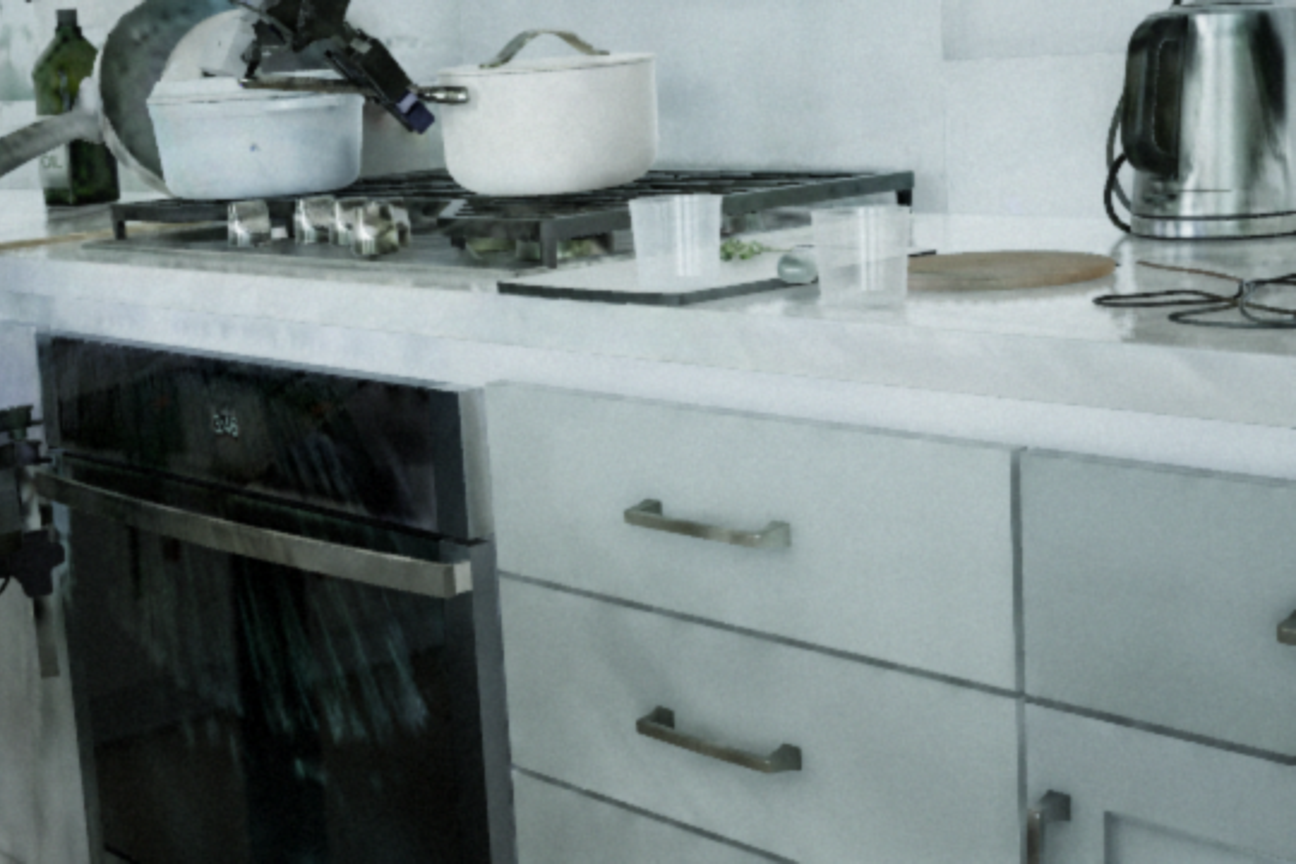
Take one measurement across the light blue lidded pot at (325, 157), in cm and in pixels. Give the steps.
Actual size ≈ 22.2 cm
Edge pixels: (160, 153), (362, 141)
Size in the image = √((362 − 160)² + (153 − 141)²) = 202 px
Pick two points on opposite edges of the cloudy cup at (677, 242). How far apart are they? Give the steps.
Actual size ≈ 6.3 cm
Edge pixels: (633, 242), (719, 242)
Size in the image = 719 − 633 = 86 px
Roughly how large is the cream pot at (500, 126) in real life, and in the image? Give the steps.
Actual size ≈ 19.4 cm
Edge pixels: (444, 138), (657, 122)
Size in the image = √((657 − 444)² + (138 − 122)²) = 214 px
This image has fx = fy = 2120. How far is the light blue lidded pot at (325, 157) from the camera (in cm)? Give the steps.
Distance from the camera = focal length × actual size ÷ size in the image = 2120 × 22.2 ÷ 202 = 233.0 cm
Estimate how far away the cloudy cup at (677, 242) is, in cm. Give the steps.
Distance from the camera = focal length × actual size ÷ size in the image = 2120 × 6.3 ÷ 86 = 155.3 cm
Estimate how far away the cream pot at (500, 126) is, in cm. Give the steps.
Distance from the camera = focal length × actual size ÷ size in the image = 2120 × 19.4 ÷ 214 = 192.2 cm
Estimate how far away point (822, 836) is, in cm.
152.5
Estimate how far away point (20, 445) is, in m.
2.061
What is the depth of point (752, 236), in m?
1.951
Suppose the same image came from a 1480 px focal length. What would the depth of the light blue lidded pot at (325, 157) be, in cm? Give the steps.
Distance from the camera = focal length × actual size ÷ size in the image = 1480 × 22.2 ÷ 202 = 162.7 cm
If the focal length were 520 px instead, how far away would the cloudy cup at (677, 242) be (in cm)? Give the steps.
Distance from the camera = focal length × actual size ÷ size in the image = 520 × 6.3 ÷ 86 = 38.1 cm
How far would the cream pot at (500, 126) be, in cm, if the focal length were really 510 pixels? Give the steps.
Distance from the camera = focal length × actual size ÷ size in the image = 510 × 19.4 ÷ 214 = 46.2 cm
